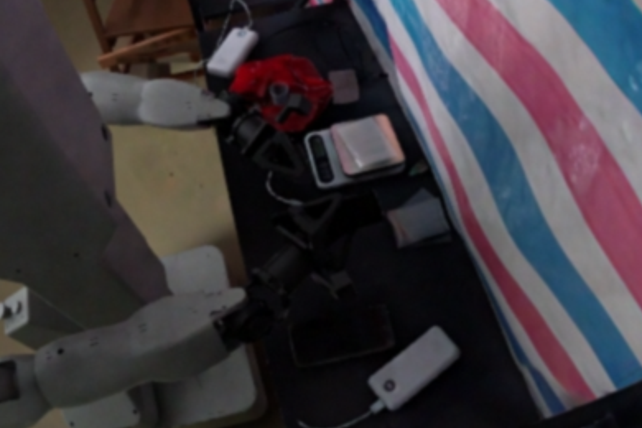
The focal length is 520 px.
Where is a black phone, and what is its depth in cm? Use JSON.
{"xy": [374, 333], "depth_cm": 83.2}
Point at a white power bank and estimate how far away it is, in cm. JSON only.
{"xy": [390, 386], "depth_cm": 76.4}
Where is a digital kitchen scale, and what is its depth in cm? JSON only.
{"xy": [330, 175], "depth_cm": 99.6}
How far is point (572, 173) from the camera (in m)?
0.493
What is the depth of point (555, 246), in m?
0.536
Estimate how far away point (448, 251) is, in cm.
91.8
